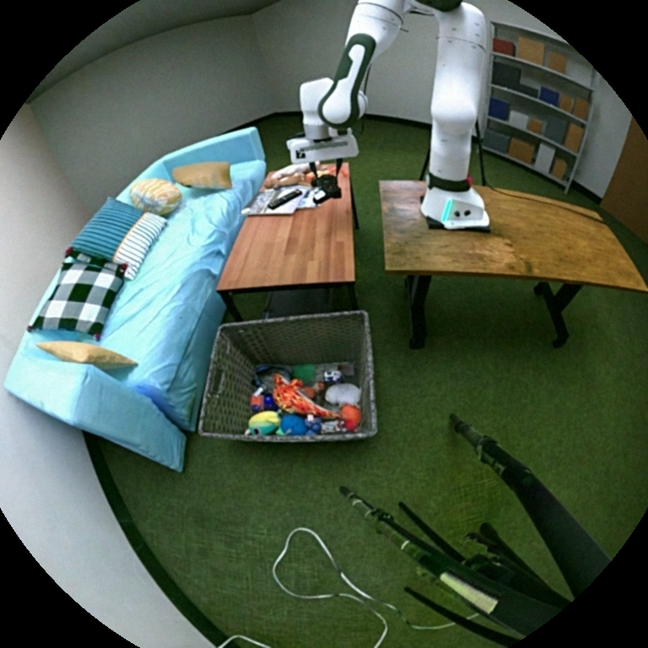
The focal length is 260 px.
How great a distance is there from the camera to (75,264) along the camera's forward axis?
81.5 centimetres

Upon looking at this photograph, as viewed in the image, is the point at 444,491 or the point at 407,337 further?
the point at 407,337

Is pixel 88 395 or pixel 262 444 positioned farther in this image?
pixel 262 444

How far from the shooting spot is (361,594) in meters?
0.56

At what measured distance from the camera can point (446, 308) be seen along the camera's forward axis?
3.831 feet

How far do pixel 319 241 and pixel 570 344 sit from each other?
55.55 inches

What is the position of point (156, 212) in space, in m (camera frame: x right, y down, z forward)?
(-0.971, -0.648, 1.171)

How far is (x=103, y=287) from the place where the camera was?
844mm

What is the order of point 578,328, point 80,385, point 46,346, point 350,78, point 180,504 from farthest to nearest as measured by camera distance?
1. point 578,328
2. point 180,504
3. point 46,346
4. point 80,385
5. point 350,78

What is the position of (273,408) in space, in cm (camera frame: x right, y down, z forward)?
(-19.4, 32.8, 94.5)

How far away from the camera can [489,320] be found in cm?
109.6

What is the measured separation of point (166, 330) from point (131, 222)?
28.84 inches

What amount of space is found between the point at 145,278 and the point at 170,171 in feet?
4.05

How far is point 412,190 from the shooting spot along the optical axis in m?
0.81

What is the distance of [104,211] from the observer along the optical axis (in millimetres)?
928

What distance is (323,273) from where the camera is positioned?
75.6 cm

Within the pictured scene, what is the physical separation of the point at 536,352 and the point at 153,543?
6.746 ft
